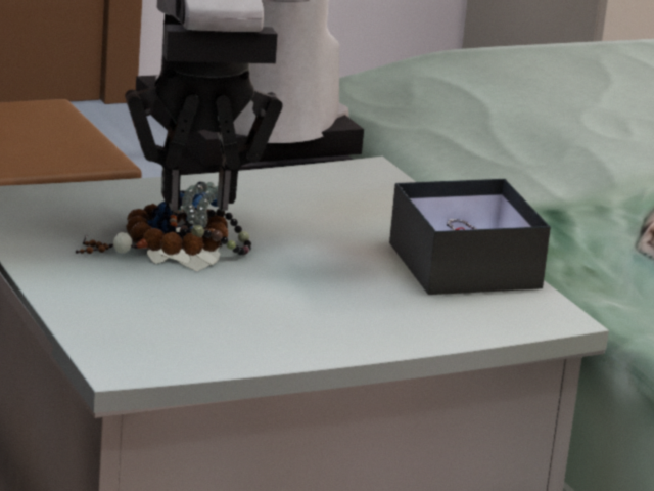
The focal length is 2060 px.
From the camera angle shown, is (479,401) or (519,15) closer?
(479,401)

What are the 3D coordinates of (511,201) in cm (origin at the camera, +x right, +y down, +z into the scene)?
(16.5, -4.0, 183.6)

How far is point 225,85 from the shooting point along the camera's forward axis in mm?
1751

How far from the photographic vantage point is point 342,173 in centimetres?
201.1

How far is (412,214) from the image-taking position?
1.78 m

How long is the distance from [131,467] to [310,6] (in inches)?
23.58

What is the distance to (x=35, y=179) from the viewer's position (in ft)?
7.65

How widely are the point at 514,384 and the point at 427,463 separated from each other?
0.321 ft

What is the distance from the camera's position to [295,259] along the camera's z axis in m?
1.80

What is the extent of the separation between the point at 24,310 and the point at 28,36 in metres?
1.82

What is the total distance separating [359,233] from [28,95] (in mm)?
1708

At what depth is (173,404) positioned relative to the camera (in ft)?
5.10

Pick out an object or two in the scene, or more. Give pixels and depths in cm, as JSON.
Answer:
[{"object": "black open box", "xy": [506, 242], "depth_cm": 174.9}, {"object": "brown bead bracelet", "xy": [142, 227], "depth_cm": 178.8}, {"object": "grey green bead bracelet", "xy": [198, 215], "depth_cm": 180.2}]

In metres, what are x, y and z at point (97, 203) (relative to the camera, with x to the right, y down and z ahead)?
(-0.210, -0.039, 1.885)

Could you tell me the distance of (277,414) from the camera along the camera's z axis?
5.306 feet

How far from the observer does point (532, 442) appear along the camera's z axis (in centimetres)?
173.9

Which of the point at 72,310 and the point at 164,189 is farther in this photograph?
the point at 164,189

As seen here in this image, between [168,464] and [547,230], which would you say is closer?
[168,464]
